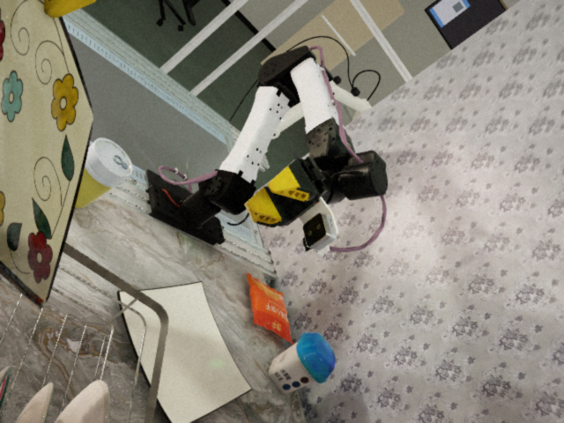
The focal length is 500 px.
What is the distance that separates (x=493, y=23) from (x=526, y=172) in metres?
0.400

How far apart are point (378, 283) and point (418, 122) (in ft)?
1.295

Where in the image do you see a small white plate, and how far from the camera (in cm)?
(40,400), 39.0 cm

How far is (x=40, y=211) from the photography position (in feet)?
1.368

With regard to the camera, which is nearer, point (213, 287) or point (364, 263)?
point (213, 287)

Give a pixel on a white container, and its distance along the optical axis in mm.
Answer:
(296, 378), 955 mm

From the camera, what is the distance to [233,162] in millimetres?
971

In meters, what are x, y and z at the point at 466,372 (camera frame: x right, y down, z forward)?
(0.336, 0.293, 0.907)

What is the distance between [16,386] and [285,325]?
24.20 inches

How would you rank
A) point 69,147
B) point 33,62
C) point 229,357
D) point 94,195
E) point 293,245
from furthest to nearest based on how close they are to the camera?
1. point 293,245
2. point 229,357
3. point 94,195
4. point 69,147
5. point 33,62

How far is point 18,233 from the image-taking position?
378 millimetres

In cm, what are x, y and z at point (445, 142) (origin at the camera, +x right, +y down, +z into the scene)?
(36.4, -15.4, 111.1)

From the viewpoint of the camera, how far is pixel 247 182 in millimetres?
977

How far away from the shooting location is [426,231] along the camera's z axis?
1.058 meters

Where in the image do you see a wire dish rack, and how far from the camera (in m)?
(152, 404), 0.549 m

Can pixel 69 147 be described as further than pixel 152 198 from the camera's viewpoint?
No

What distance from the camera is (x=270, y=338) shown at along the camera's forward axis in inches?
41.54

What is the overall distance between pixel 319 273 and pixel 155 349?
1.686 ft

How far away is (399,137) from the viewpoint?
3.897ft

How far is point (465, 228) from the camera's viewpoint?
1.009 meters
